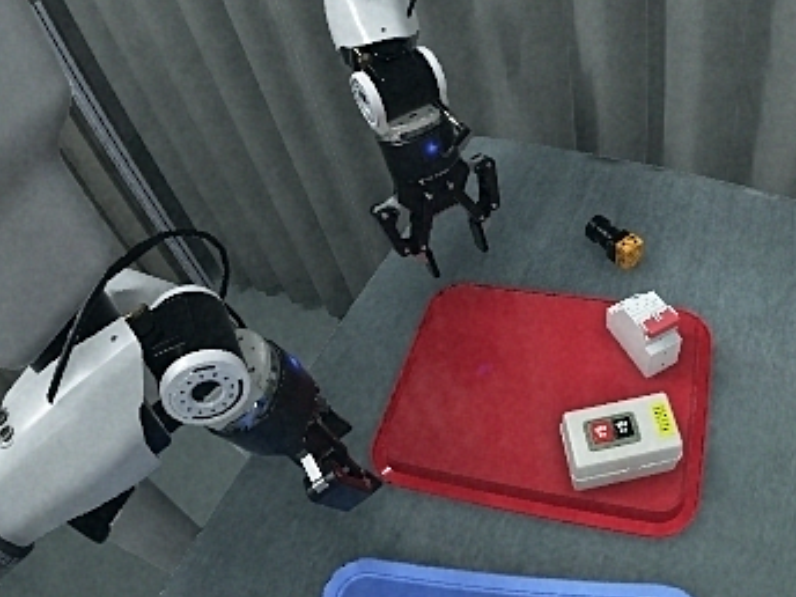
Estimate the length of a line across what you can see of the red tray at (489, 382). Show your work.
True size ≈ 31.4 cm
Edge pixels: (395, 388), (705, 428)
Apparent size = √((705 − 395)² + (428 − 388)²) = 313 px
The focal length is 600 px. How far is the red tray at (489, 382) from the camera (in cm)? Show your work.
Distance from the camera = focal length × true size / apparent size = 600 × 31.4 / 313 = 60.2 cm
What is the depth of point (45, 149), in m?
0.438
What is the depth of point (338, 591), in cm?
48.1
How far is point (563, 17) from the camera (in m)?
0.728
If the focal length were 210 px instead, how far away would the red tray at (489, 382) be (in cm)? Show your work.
Distance from the camera = focal length × true size / apparent size = 210 × 31.4 / 313 = 21.1 cm
